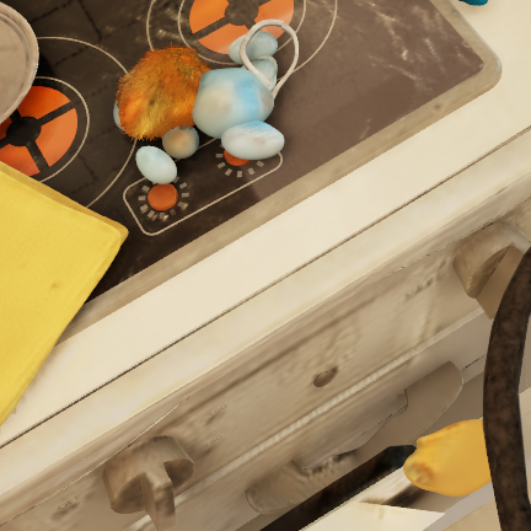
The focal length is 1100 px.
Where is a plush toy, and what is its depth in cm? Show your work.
Pixel: (237, 97)
Edges: (116, 126), (282, 84)
Size in the image = sqrt((282 - 116)^2 + (126 - 84)^2) = 171 px
True size: about 7.3 cm
Distance from the camera = focal length * true size / size in the image = 1100 * 7.3 / 171 = 47.0 cm
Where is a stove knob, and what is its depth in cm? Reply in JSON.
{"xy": [146, 488], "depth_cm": 46.7}
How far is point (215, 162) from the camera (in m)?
0.48
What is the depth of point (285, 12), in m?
0.51
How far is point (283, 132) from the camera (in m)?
0.48
